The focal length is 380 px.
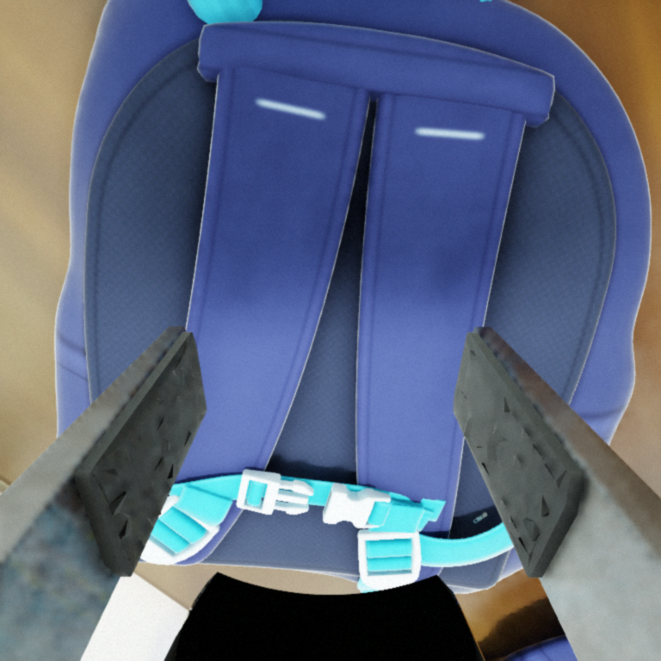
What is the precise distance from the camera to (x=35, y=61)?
0.543 feet

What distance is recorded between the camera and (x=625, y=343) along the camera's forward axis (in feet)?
0.544

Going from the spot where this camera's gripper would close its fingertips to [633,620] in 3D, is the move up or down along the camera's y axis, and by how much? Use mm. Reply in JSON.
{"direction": "down", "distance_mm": 23}

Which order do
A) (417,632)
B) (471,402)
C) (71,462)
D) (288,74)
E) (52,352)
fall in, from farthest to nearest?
(52,352)
(288,74)
(471,402)
(71,462)
(417,632)

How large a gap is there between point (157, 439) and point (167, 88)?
116 mm

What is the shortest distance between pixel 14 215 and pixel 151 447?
0.200 meters

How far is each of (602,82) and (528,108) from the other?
3.4 centimetres

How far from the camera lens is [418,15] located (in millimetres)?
121

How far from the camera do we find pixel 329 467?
0.190 m

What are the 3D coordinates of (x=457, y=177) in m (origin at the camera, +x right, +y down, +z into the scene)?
(0.042, -0.051, 0.126)

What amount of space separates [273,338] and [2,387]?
0.217 m

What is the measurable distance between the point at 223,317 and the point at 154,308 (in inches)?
1.46

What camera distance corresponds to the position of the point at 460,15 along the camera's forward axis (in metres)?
0.121

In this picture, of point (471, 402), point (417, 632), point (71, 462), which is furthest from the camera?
point (471, 402)

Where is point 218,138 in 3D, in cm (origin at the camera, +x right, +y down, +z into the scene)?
(-3.6, -6.2, 12.2)

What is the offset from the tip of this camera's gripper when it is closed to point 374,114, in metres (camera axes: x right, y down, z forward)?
(0.015, -0.083, 0.032)

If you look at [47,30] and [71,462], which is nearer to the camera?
[71,462]

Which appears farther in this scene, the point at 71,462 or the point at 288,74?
the point at 288,74

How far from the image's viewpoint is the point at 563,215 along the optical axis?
137 millimetres

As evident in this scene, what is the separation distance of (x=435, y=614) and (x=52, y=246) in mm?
248

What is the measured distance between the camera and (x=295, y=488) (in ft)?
0.576

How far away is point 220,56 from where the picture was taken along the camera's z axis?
11.6cm

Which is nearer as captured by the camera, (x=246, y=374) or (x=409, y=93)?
(x=409, y=93)

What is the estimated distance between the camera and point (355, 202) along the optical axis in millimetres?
139

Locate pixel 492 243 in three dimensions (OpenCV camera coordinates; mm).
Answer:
(57, -31, 133)

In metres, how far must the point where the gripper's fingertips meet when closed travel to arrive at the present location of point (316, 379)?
0.076

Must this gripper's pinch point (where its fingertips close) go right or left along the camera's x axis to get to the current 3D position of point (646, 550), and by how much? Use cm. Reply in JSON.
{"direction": "right", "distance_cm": 3.5}
